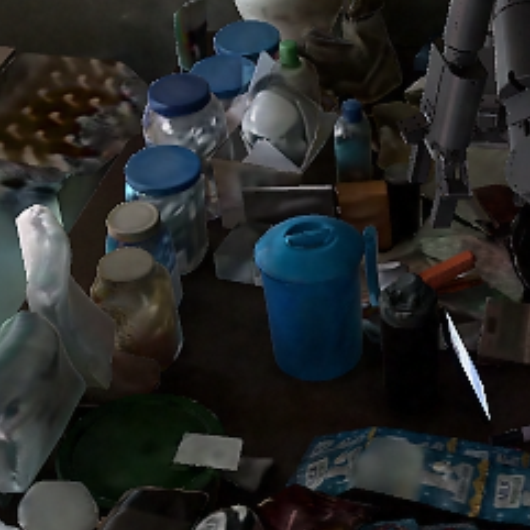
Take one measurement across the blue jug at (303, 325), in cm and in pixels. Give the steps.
Physical size ≈ 12.0 cm
Opposite edges: (270, 328), (362, 320)
Apparent size = √((362 − 270)² + (328 − 320)²) = 92 px
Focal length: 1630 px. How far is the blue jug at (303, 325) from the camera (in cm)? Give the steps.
Depth = focal length × physical size ÷ apparent size = 1630 × 12.0 ÷ 92 = 212.6 cm
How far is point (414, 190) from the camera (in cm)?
232.7
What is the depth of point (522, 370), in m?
2.137
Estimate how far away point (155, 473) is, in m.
1.899
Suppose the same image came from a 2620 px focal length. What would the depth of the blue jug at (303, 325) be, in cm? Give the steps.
Depth = focal length × physical size ÷ apparent size = 2620 × 12.0 ÷ 92 = 341.7 cm
